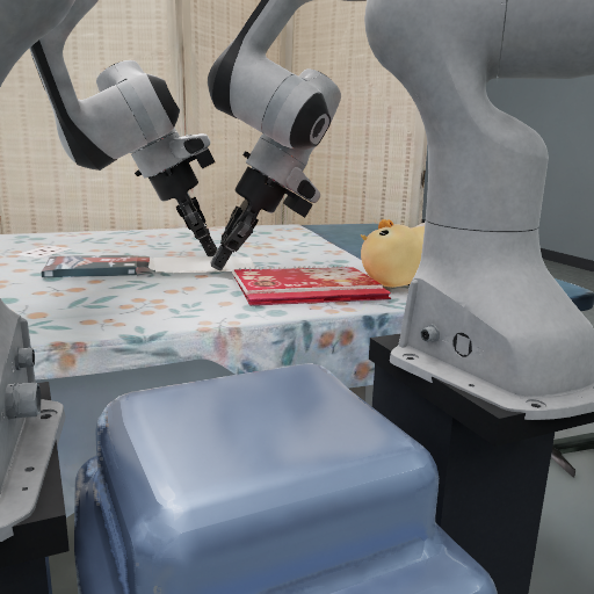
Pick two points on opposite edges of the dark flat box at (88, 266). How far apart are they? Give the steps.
Physical span ≈ 17.6 cm
Endpoints: (45, 266), (155, 266)
Span in pixels = 155 - 45 = 110 px
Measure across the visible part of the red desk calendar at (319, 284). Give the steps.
Physical span ≈ 21.6 cm
Endpoints: (238, 286), (380, 283)
Span in pixels = sqrt((380 - 238)^2 + (286 - 283)^2) = 142 px
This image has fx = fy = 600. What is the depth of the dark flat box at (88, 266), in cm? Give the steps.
Distance = focal length * physical span / span in pixels = 600 * 17.6 / 110 = 96.0 cm
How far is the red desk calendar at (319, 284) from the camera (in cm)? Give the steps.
Distance = focal length * physical span / span in pixels = 600 * 21.6 / 142 = 91.3 cm
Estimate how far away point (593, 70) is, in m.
0.529
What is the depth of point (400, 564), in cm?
41.4
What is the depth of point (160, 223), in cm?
141.9
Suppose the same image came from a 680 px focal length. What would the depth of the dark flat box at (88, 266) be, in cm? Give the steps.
Distance = focal length * physical span / span in pixels = 680 * 17.6 / 110 = 108.8 cm
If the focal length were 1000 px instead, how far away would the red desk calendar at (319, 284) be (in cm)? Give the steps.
Distance = focal length * physical span / span in pixels = 1000 * 21.6 / 142 = 152.1 cm
